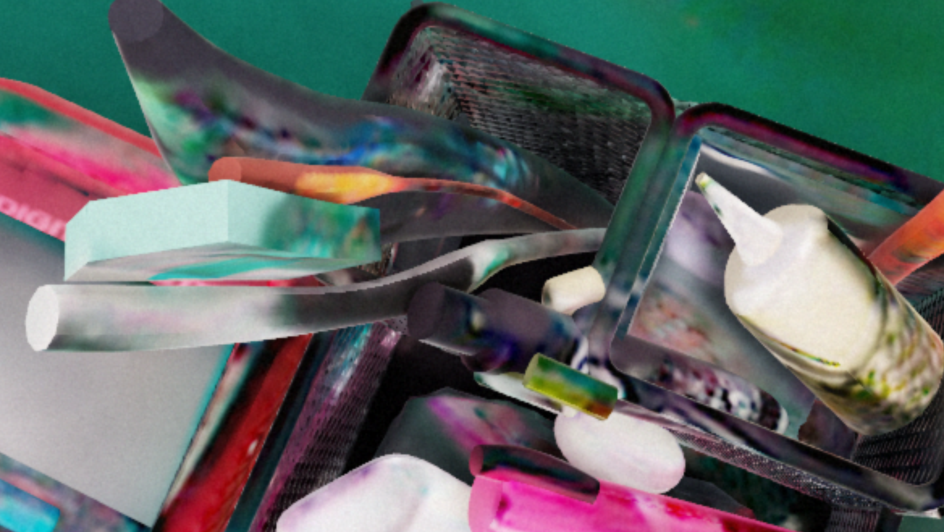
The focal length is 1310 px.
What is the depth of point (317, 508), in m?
0.224
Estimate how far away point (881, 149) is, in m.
0.292
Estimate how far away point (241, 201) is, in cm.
12.5
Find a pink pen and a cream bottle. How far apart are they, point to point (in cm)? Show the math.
Pink pen: at (563, 515), depth ≈ 22.1 cm
Cream bottle: at (862, 374), depth ≈ 20.1 cm
Gap across the image ≈ 5.3 cm
Depth gap = 22.1 - 20.1 = 2.0 cm
Total distance = sqrt(gap across the image^2 + depth gap^2) = sqrt(5.3^2 + 2.0^2) = 5.7 cm
